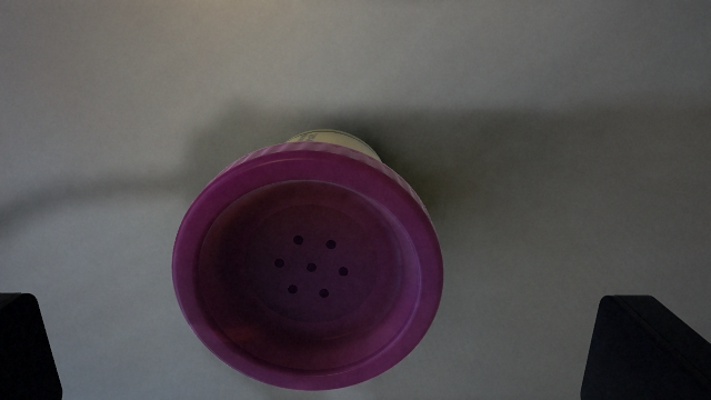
Operator: From what the wrist cam shows, up or down to be dead-on the surface at <149, 397>?
Robot: down
Operator: For alignment with the surface at <148, 18>, would you move the gripper left or right?
Robot: left
Operator: From what the wrist cam shows, up or down to be dead-on the surface at <148, 18>?
Robot: up
Operator: How far off is the surface at <652, 176> from the hand's fingertips in cm? Just the number.
Robot: 11.1
Operator: Relative to my gripper, is the surface at <149, 397> on the left or the right?
Robot: left
Operator: How much reach is still needed along the approach axis to get level with the surface at <148, 18> in cm? Just the number.
Robot: 5.5
Operator: Along the approach direction, how far is the surface at <149, 397> past the fingertips in cm? Just the number.
Robot: 5.7
